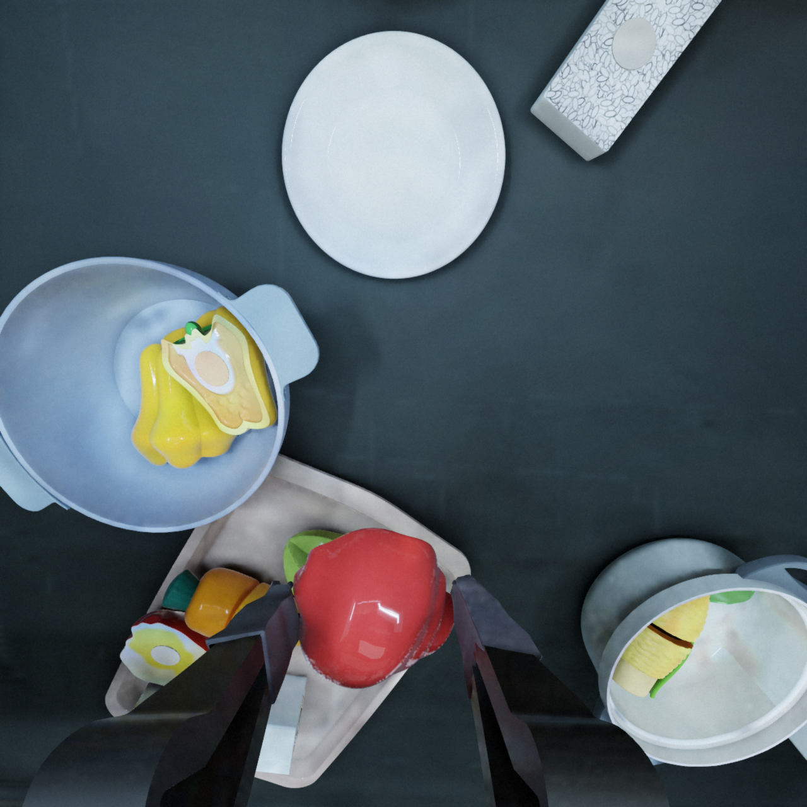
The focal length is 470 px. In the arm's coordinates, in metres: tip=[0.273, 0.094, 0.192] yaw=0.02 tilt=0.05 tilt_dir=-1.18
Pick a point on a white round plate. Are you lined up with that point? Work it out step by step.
White round plate: pixel (381, 186)
Going straight down, the gripper lands at: (384, 454)
Offset right in the image ≈ 0.001 m
Offset up in the image ≈ 0.137 m
Image right, in the arm's axes = (cos(yaw), sin(yaw)) = (cos(0.02), sin(0.02)) = (1.000, 0.020)
Image up, in the arm's axes = (-sin(yaw), cos(yaw)) = (-0.020, 1.000)
Move = offset right × image right + offset up × image up = 0.001 × (1.000, 0.020) + 0.137 × (-0.020, 1.000) = (-0.002, 0.137) m
New position = tip + move = (0.273, 0.094) + (-0.002, 0.137) = (0.271, 0.231) m
Distance to move = √((-0.002)² + 0.137²) = 0.137 m
Lined up (within 0.02 m)? 0.137 ≥ 0.02, so no
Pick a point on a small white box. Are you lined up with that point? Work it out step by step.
Small white box: pixel (609, 98)
Going straight down, the gripper lands at: (384, 454)
Offset right in the image ≈ 0.096 m
Offset up in the image ≈ 0.167 m
Image right, in the arm's axes = (cos(yaw), sin(yaw)) = (cos(0.02), sin(0.02)) = (1.000, 0.020)
Image up, in the arm's axes = (-sin(yaw), cos(yaw)) = (-0.020, 1.000)
Move = offset right × image right + offset up × image up = 0.096 × (1.000, 0.020) + 0.167 × (-0.020, 1.000) = (0.093, 0.169) m
New position = tip + move = (0.273, 0.094) + (0.093, 0.169) = (0.366, 0.263) m
Distance to move = √(0.093² + 0.169²) = 0.193 m
Lined up (within 0.02 m)? 0.193 ≥ 0.02, so no
